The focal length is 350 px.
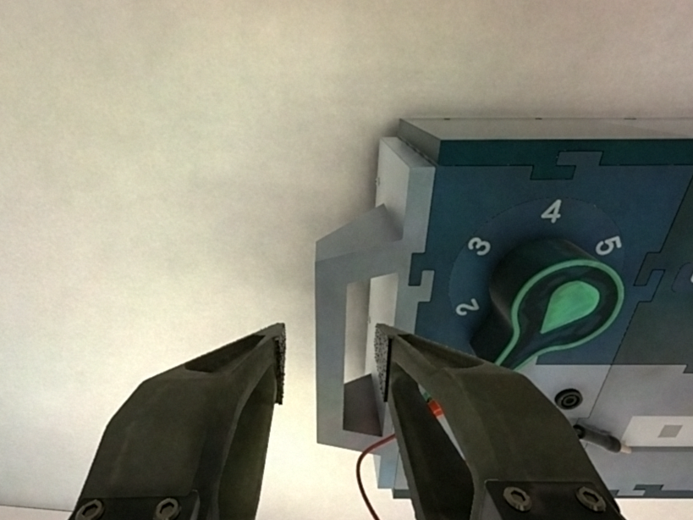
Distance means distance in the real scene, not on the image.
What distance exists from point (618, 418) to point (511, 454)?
0.191 m

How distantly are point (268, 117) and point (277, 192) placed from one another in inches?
1.80

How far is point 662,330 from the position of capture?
184mm

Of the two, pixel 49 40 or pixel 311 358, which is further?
pixel 311 358

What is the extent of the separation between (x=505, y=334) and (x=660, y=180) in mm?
84

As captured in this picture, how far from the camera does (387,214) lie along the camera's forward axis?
6.96 inches

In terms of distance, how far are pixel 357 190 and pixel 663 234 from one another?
144mm

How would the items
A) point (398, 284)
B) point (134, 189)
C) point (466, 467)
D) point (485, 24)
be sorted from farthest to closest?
1. point (134, 189)
2. point (485, 24)
3. point (398, 284)
4. point (466, 467)

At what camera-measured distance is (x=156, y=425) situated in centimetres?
6.5

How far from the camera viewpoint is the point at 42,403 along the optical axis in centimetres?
28.9

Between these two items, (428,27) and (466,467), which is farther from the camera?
(428,27)

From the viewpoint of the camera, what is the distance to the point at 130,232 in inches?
8.74

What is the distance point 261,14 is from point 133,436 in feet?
0.635

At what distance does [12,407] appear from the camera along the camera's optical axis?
289 millimetres

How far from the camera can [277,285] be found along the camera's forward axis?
0.250 m

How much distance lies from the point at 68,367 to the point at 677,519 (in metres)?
0.604

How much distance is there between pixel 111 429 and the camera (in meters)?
0.063

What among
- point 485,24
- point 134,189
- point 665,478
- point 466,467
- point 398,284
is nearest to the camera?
point 466,467

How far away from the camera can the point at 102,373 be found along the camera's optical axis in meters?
0.278

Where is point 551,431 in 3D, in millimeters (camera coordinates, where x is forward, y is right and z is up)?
(72, 37, -31)

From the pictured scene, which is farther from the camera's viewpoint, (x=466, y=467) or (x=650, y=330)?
(x=650, y=330)

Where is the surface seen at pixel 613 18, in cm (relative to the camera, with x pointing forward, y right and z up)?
(18.7, 13.8, 12.8)

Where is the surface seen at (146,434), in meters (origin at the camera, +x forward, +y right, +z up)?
(0.063, -0.037, -0.031)
